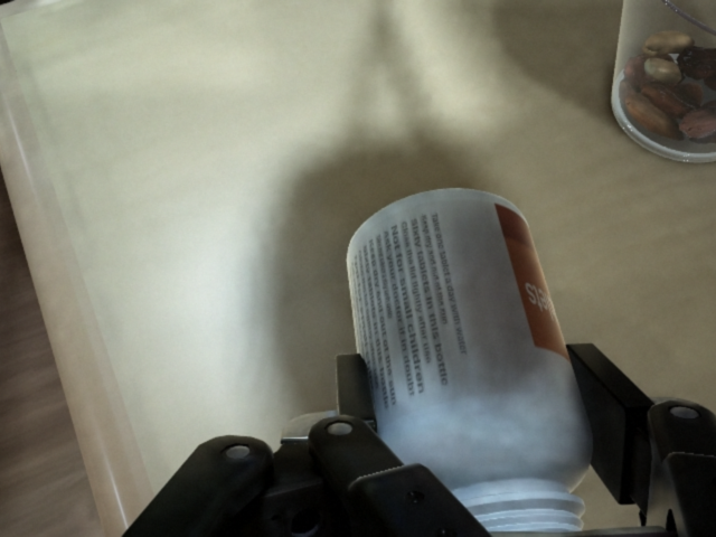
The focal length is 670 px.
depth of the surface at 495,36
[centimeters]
28.8 centimeters
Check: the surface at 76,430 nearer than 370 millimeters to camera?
yes
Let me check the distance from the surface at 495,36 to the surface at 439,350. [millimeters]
192 millimeters
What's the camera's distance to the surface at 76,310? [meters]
0.222 meters
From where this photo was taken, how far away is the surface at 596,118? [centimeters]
26.6 centimeters
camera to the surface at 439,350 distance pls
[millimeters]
143 millimeters
